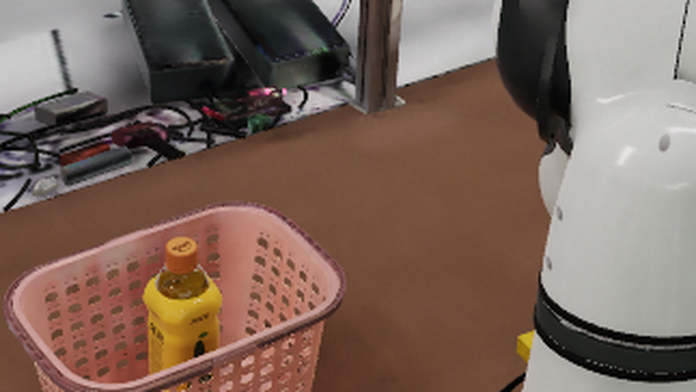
What is the depth value of the power supply at [169, 52]? (Unit: feet)
Answer: The depth is 6.7 ft.
Now find how far pixel [14, 46] is from the power supply at [169, 52]. (Unit: feet)
Answer: About 0.8 ft.
What's the depth of pixel [85, 54] in this frame? (Unit: feet)
Answer: Around 7.0 ft.
Not the pixel distance, the real one: how far is pixel [212, 42] from pixel [313, 123]? (Unit: feet)
Answer: They're about 0.6 ft apart.
